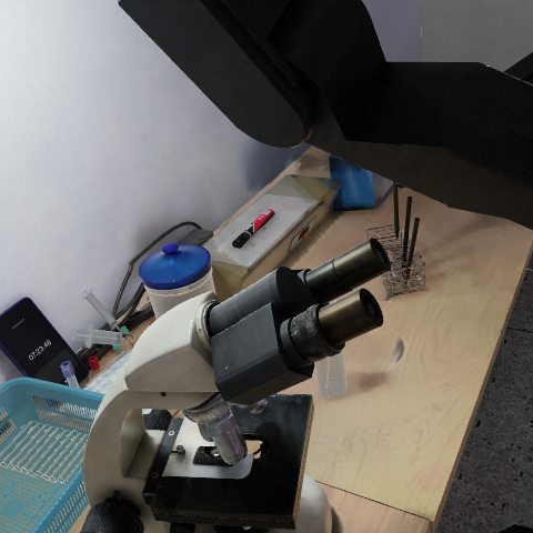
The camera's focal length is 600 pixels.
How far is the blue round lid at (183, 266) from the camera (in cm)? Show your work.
True size ≈ 11.5 cm
Edge pixels: (138, 266), (210, 266)
Apparent size = 210 - 138 = 72 px
Distance from the camera = focal length × true size / apparent size = 600 × 11.5 / 72 = 95.8 cm
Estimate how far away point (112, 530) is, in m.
0.54
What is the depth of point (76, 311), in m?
1.01
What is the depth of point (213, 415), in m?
0.48
